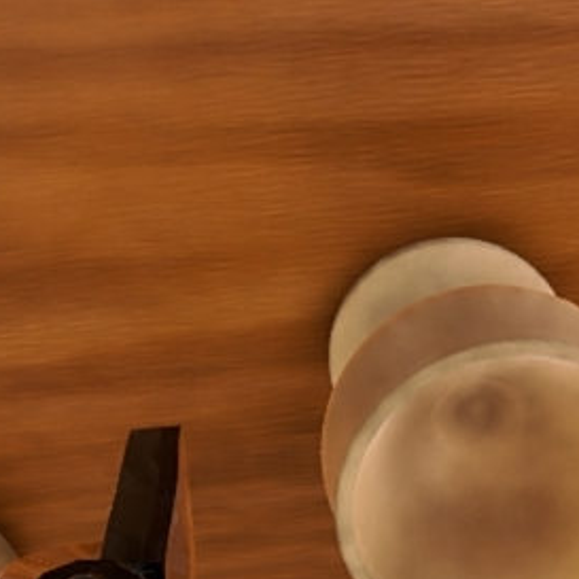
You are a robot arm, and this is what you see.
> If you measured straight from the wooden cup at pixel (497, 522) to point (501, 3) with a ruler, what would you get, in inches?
3.2 inches
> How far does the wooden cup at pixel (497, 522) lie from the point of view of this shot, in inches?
6.8 inches
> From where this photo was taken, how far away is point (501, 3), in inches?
7.4 inches
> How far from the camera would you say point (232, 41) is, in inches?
7.4 inches
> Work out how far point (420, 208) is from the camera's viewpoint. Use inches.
7.8 inches
